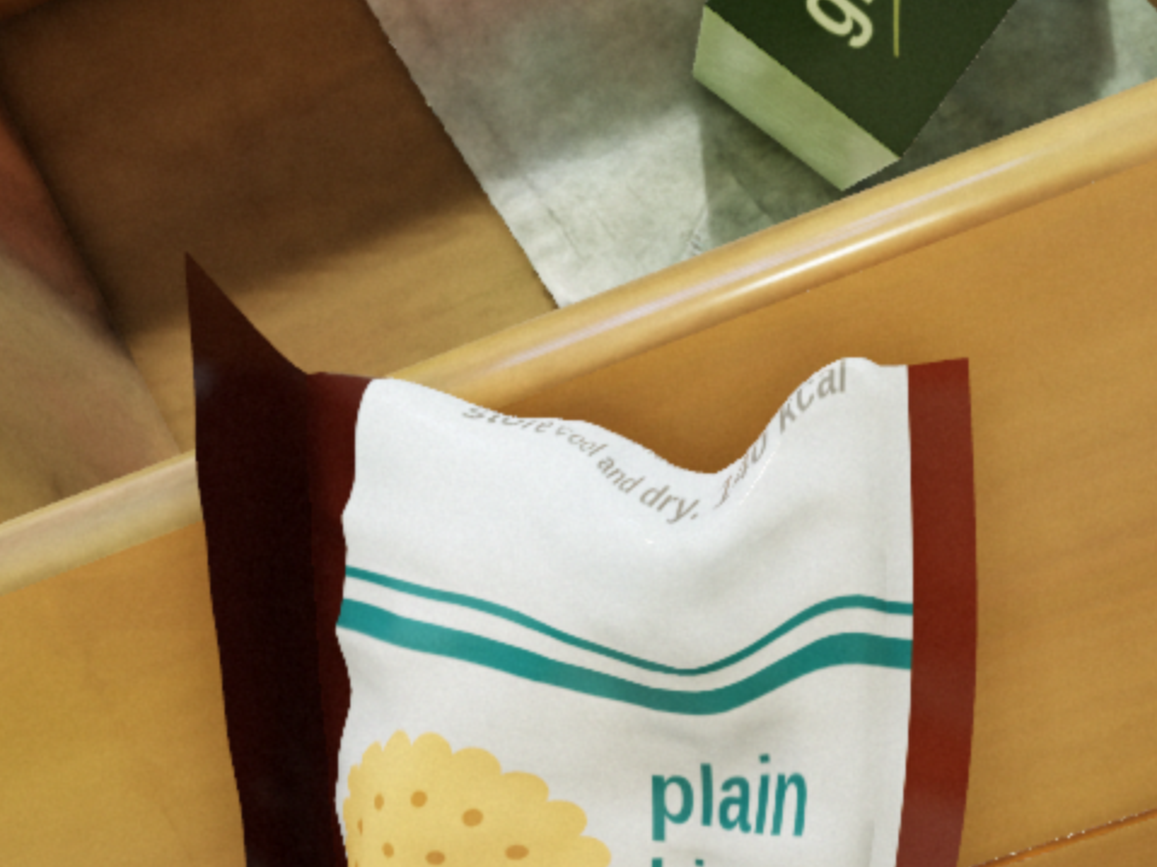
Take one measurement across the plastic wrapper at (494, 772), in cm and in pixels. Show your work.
Physical span ~ 7.8 cm
Endpoints: (227, 736), (960, 836)
Span in pixels = sqrt((960 - 227)**2 + (836 - 736)**2) = 740 px
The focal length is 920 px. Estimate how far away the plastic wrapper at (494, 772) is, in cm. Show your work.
Distance from the camera = focal length * physical span / span in pixels = 920 * 7.8 / 740 = 9.7 cm
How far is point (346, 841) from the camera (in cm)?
10.3
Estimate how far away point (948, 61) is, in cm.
25.0
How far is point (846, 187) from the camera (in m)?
0.325
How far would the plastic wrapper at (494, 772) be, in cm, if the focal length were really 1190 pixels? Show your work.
Distance from the camera = focal length * physical span / span in pixels = 1190 * 7.8 / 740 = 12.5 cm
